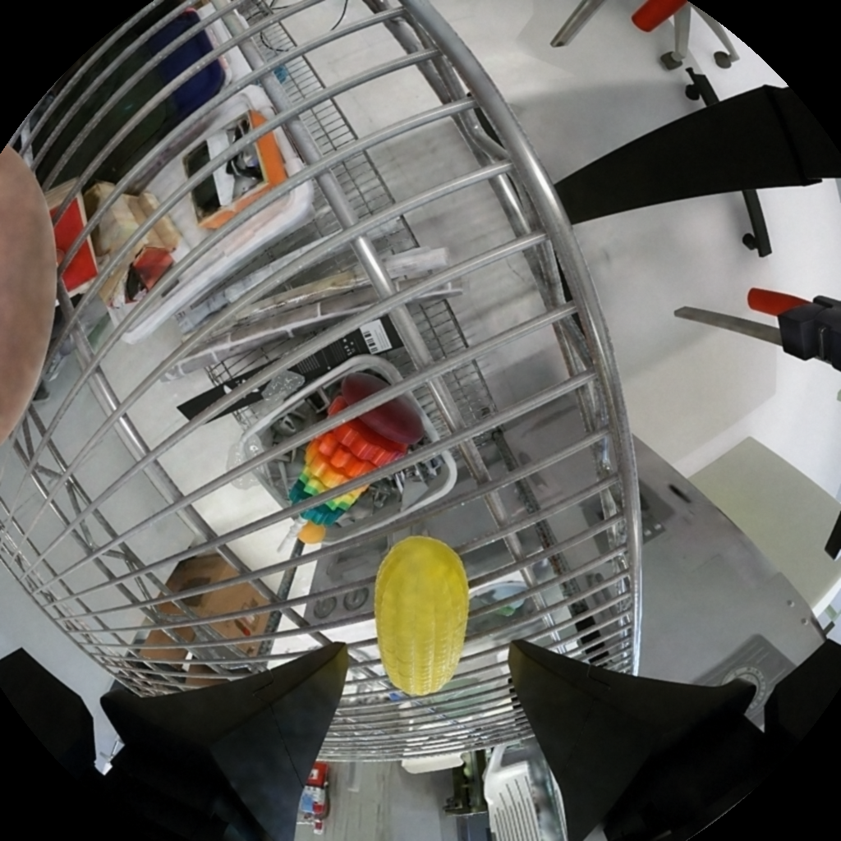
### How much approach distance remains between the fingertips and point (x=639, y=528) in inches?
0.4 inches.

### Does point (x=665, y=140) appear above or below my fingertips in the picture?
Above.

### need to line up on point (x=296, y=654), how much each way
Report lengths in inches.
Left 2.6 inches / down 1.7 inches.

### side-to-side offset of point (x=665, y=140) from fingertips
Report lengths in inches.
Right 9.6 inches.

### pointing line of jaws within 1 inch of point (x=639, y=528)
Nope.

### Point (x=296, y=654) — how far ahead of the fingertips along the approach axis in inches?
1.7 inches.

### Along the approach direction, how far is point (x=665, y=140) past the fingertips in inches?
4.0 inches.

